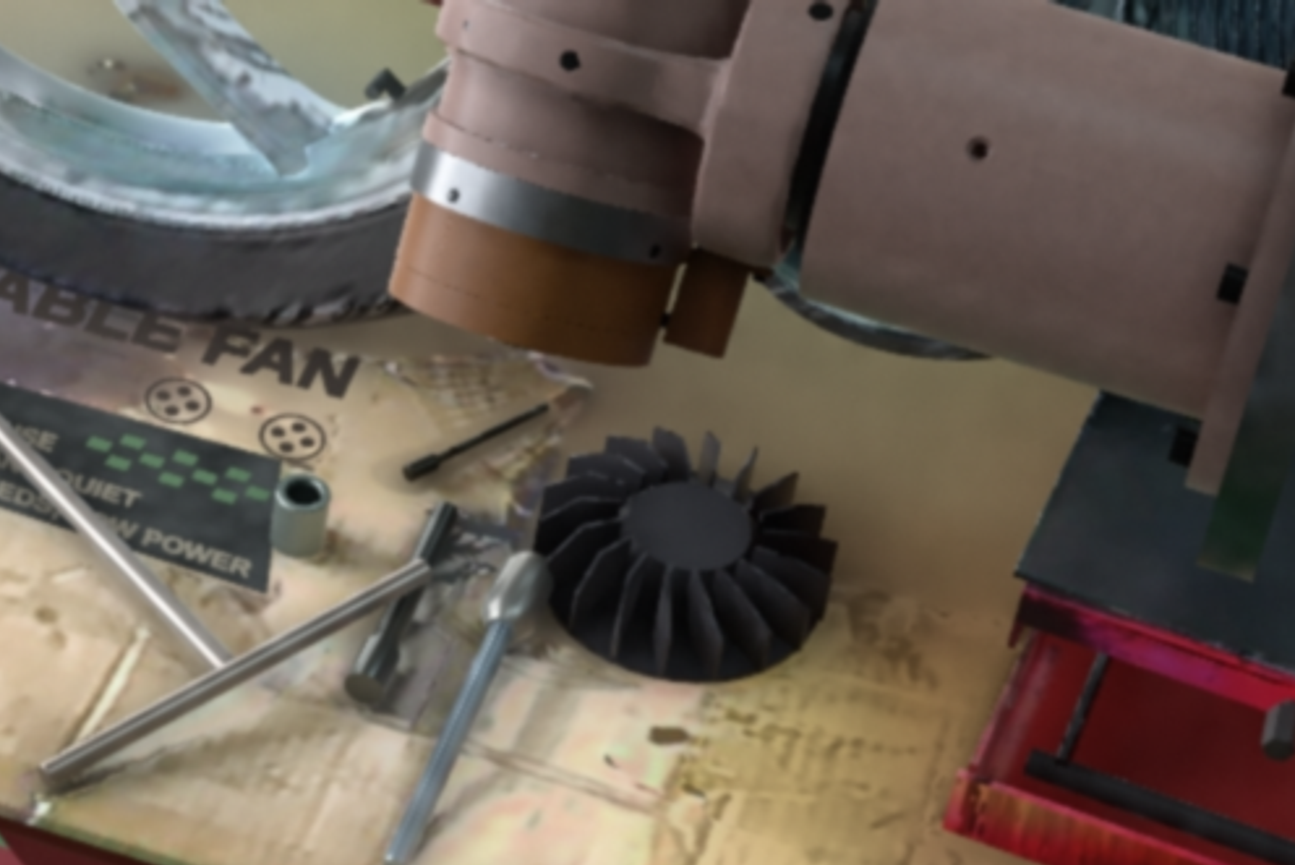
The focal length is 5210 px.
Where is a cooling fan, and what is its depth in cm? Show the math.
Location: (646, 560)
Opposite edges: (538, 526), (832, 585)
Span in pixels = √((832 − 538)² + (585 − 526)²) = 300 px
Real span ≈ 12.5 cm
Distance = focal length × real span ÷ span in pixels = 5210 × 12.5 ÷ 300 = 217.1 cm
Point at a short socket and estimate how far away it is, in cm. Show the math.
Location: (296, 505)
Opposite edges: (294, 558), (306, 473)
Span in pixels = √((306 − 294)² + (558 − 473)²) = 86 px
Real span ≈ 3.6 cm
Distance = focal length × real span ÷ span in pixels = 5210 × 3.6 ÷ 86 = 218.1 cm
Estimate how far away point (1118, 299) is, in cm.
133.2
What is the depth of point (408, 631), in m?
2.16
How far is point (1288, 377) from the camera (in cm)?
128.9
